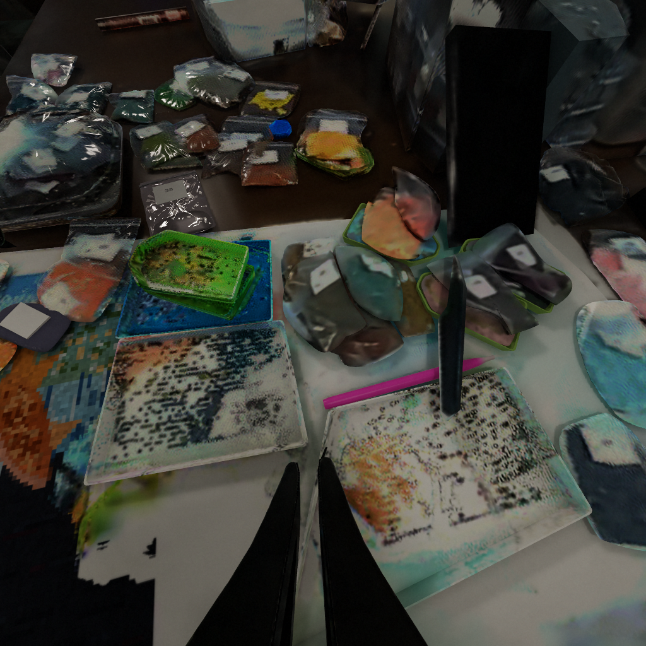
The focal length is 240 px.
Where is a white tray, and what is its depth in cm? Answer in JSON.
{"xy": [167, 376], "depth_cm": 16.1}
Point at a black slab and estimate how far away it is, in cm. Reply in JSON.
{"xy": [506, 59], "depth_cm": 18.9}
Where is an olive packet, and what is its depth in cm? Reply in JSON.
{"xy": [168, 152], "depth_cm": 24.9}
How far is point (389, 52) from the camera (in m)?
0.32
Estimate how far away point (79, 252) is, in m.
0.20
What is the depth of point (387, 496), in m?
0.14
